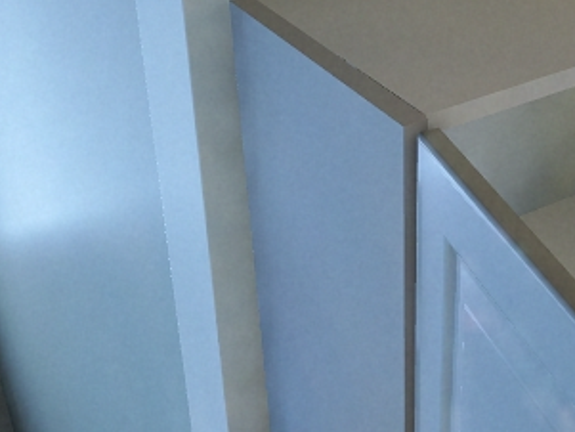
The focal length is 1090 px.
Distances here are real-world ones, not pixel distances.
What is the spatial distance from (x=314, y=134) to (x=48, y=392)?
1784mm

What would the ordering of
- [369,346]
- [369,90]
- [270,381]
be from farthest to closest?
[270,381] → [369,346] → [369,90]

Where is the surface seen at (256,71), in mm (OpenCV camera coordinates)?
(-28, -132, 1009)

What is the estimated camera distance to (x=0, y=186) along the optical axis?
2242 mm

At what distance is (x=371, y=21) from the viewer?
0.960 m

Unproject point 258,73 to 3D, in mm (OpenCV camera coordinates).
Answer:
(-26, -130, 1006)

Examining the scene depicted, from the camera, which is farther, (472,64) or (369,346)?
(369,346)

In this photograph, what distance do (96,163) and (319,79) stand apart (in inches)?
26.80

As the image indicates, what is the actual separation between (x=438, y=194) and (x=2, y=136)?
1424 millimetres

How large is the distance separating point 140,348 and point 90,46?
48.4cm

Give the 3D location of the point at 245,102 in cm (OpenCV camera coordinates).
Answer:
(-4.0, -10.9, 105.7)

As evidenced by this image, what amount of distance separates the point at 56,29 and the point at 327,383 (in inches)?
26.02

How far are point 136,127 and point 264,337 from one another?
29.1 centimetres

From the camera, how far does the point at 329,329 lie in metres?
1.046

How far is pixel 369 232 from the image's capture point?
90.1 cm

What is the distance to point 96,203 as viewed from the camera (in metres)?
1.584

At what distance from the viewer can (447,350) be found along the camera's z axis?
33.26 inches

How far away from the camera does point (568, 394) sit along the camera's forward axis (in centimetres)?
63.9

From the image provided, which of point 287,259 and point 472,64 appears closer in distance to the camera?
point 472,64

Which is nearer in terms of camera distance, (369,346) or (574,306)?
(574,306)

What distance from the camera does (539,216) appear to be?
1.341m

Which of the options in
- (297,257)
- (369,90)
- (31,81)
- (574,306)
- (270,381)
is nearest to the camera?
(574,306)

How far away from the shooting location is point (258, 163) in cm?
107.6
